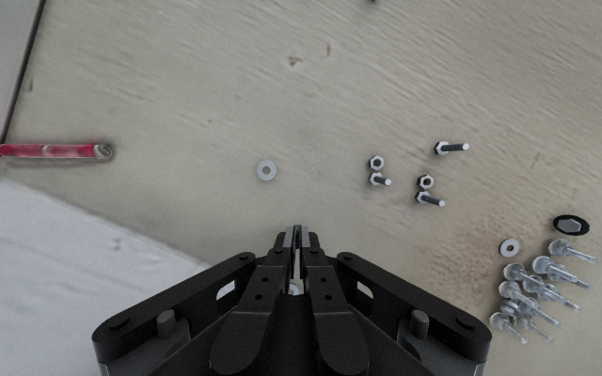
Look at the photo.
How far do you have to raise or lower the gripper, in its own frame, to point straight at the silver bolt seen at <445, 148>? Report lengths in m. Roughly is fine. Up by 0.07 metres.
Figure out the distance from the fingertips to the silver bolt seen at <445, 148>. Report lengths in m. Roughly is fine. 0.15 metres.
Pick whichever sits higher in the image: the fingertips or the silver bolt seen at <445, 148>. The silver bolt seen at <445, 148>.
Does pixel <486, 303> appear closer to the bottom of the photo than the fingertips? Yes.
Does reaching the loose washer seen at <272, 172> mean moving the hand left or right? Left.
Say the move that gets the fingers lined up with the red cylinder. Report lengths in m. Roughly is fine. Left by 0.24 metres, up by 0.07 metres.
